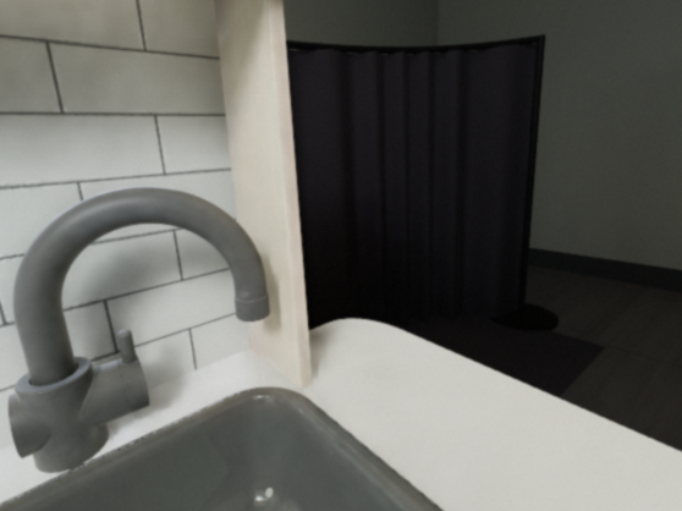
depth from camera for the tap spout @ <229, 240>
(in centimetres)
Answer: 19.6cm from the camera.
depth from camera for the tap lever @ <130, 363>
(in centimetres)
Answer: 20.4cm from the camera.
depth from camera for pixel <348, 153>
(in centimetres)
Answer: 125.6cm from the camera.
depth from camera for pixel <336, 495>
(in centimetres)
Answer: 19.0cm from the camera.
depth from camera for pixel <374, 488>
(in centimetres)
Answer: 17.1cm from the camera.
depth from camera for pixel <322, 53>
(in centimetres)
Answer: 110.9cm from the camera.
